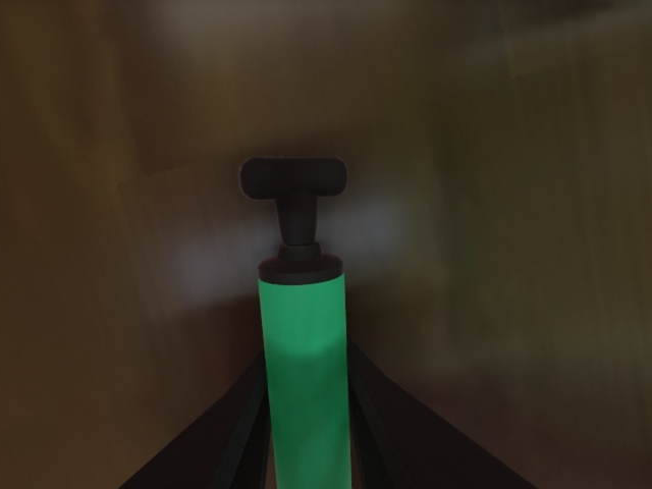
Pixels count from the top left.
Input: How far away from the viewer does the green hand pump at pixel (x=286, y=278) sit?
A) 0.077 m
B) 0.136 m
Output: A
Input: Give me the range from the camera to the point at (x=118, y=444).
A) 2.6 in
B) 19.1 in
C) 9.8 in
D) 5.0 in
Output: D
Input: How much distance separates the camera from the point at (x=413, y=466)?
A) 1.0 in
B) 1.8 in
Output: B
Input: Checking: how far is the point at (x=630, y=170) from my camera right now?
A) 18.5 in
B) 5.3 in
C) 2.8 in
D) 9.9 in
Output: B
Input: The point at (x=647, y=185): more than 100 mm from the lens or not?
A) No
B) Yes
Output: B
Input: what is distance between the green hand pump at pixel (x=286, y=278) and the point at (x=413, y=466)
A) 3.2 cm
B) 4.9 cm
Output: B
